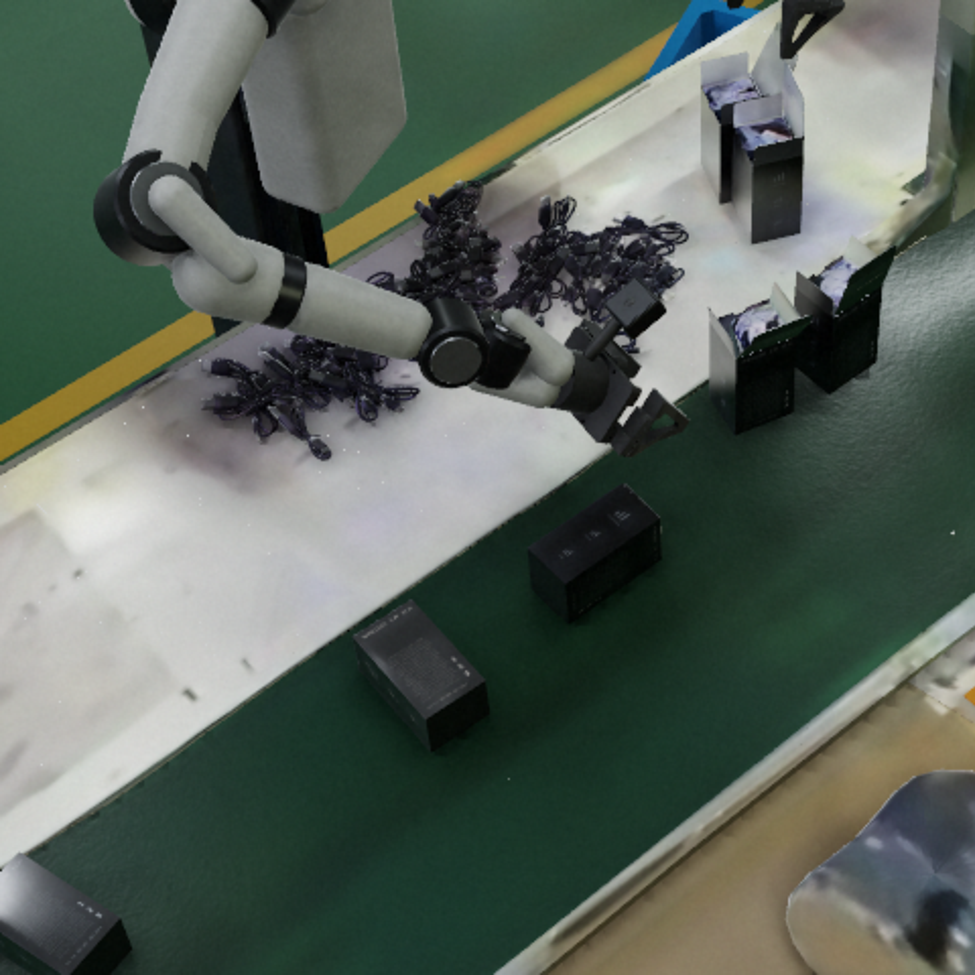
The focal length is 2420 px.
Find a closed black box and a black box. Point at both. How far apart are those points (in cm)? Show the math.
Closed black box: pixel (413, 642), depth: about 221.7 cm
Black box: pixel (740, 393), depth: about 238.5 cm
Gap across the image: about 38.6 cm
Depth gap = 238.5 - 221.7 = 16.8 cm
Distance = sqrt(gap across the image^2 + depth gap^2) = sqrt(38.6^2 + 16.8^2) = 42.1 cm
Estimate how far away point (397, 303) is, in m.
2.091
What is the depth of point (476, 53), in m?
3.909
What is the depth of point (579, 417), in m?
2.241
